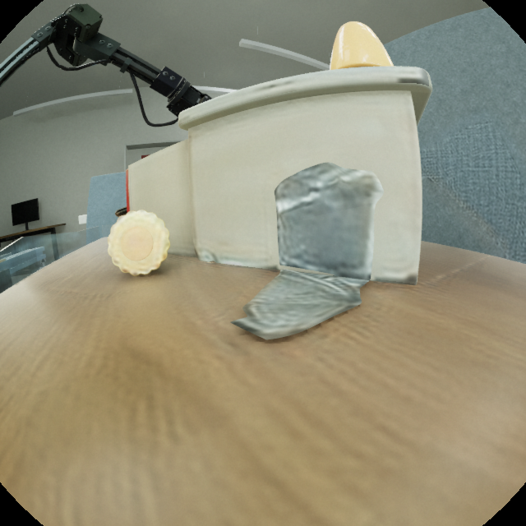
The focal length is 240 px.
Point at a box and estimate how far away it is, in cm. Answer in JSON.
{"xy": [365, 134], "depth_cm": 8.8}
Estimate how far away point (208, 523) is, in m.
0.016
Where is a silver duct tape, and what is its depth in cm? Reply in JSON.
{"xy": [335, 233], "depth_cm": 10.6}
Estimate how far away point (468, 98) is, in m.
0.134
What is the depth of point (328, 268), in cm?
11.2
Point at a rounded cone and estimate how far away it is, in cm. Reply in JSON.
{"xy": [352, 45], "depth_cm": 7.3}
